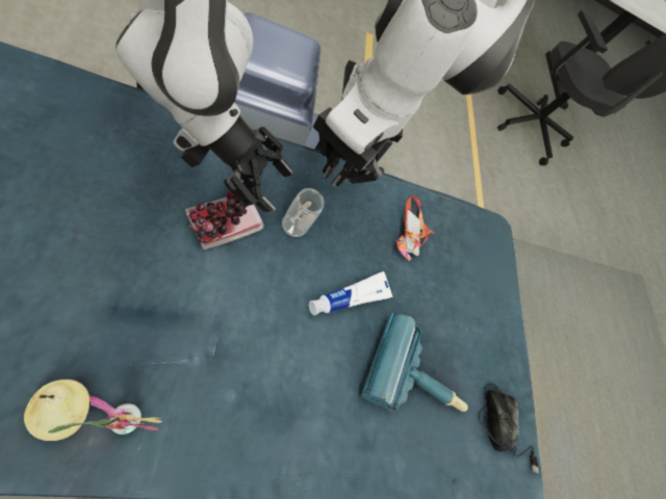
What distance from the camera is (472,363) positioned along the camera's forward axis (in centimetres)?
84.9

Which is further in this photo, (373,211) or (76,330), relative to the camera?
(373,211)

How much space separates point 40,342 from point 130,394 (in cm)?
15.3

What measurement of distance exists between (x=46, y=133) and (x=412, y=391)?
2.774 feet

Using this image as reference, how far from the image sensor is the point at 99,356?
1.955 ft

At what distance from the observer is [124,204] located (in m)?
0.698

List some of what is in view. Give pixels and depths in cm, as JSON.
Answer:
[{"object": "clear jar", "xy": [295, 220], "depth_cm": 74.1}, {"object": "dark red grapes", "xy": [216, 221], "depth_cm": 69.2}, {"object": "black computer mouse", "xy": [503, 423], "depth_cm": 77.7}, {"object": "teal lint roller", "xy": [403, 385], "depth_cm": 72.8}]

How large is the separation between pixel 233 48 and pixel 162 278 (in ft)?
1.321

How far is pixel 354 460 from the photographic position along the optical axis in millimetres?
678

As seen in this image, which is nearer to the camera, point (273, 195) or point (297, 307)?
point (297, 307)

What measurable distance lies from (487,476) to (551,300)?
1.614 m

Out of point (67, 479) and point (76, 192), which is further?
point (76, 192)

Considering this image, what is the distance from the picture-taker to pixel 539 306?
2049 millimetres

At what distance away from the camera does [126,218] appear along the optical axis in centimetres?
69.0

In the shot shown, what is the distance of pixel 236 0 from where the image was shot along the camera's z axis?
2075 mm

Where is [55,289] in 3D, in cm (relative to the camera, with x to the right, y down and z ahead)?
(-44.1, 6.4, 60.8)

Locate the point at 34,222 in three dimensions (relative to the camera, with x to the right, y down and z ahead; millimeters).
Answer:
(-493, -44, 632)

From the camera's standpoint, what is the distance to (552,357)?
1.945 metres
